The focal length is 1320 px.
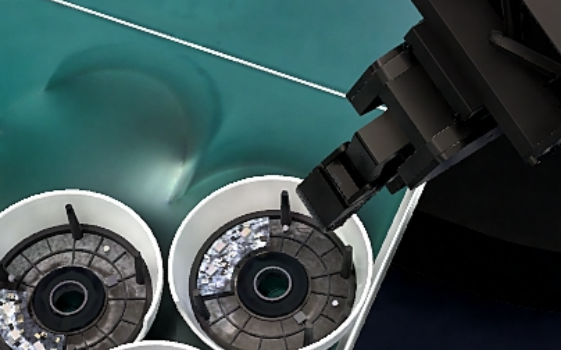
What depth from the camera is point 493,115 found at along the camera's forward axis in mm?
556

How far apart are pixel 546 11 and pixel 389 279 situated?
1.148 metres

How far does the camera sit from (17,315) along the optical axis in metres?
0.777

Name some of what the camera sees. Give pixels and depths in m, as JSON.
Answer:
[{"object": "white cover", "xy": [238, 296], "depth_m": 0.783}]

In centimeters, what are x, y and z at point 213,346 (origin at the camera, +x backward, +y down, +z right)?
(-75.8, 9.9, -3.9)

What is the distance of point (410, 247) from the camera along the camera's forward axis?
1.436 metres

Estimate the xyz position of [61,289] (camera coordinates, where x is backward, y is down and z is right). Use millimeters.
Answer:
(-794, 69, -132)

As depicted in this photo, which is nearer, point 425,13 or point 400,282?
point 425,13

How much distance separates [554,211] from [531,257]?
0.177 ft

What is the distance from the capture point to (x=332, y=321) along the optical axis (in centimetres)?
77.3

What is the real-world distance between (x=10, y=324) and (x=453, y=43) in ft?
1.150

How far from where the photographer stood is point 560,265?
1.353 m

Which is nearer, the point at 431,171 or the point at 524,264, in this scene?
the point at 431,171

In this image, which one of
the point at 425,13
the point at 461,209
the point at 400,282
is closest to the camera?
the point at 425,13

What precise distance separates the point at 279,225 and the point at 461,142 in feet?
0.845

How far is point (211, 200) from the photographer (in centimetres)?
78.9

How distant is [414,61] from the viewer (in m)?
0.575

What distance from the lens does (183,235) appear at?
78.1 centimetres
